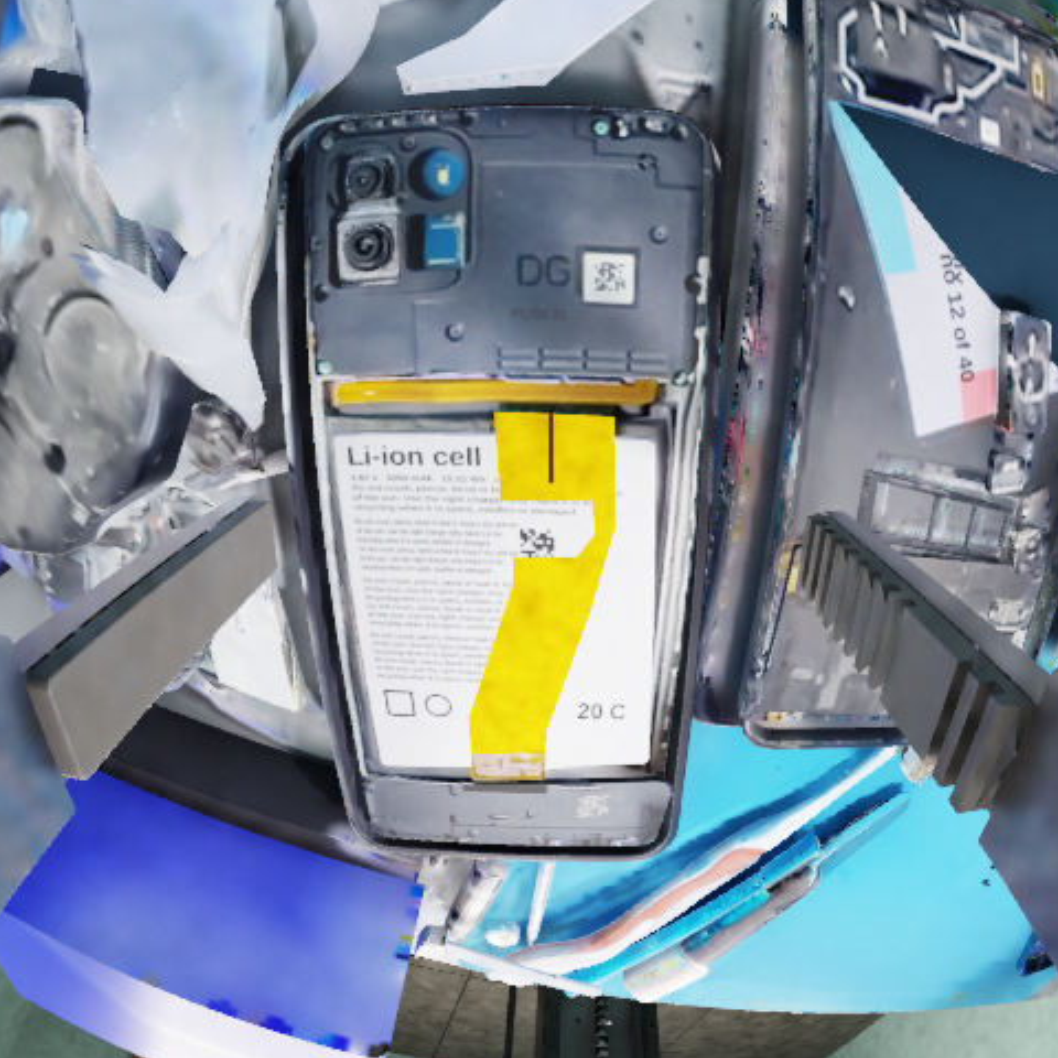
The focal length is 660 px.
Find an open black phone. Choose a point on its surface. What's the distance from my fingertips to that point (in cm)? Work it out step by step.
Where the fingertips would meet: at (536, 540), depth ≈ 9.8 cm
Open black phone: at (530, 534), depth ≈ 12.7 cm
Forward = object depth - fingertip depth = 12.7 - 9.8 = 2.9 cm
Right of the fingertips ≈ -0.2 cm
Down from the fingertips ≈ -0.2 cm
Straight-line distance = sqrt(forward^2 + right^2 + down^2) = sqrt(2.9^2 + (-0.2)^2 + (-0.2)^2) = 2.9 cm
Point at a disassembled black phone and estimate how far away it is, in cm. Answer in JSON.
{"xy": [902, 336], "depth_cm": 10.9}
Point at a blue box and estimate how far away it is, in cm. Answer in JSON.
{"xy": [148, 913], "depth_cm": 12.8}
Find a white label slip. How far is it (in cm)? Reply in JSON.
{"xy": [521, 38], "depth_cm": 9.3}
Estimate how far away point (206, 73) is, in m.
0.070
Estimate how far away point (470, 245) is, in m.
0.105
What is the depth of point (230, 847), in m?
0.156
